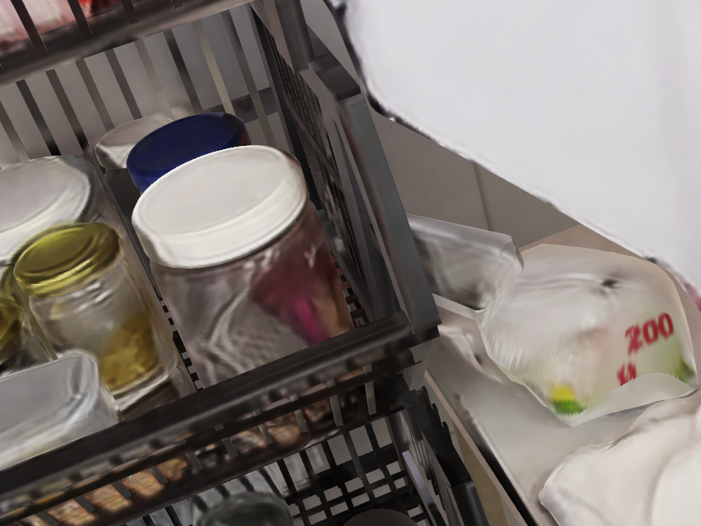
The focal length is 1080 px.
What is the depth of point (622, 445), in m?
0.570
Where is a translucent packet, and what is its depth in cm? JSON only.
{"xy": [544, 336], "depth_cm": 65.5}
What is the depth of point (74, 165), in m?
0.637
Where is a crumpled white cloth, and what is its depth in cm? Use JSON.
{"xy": [692, 485], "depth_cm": 51.7}
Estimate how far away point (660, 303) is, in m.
0.623
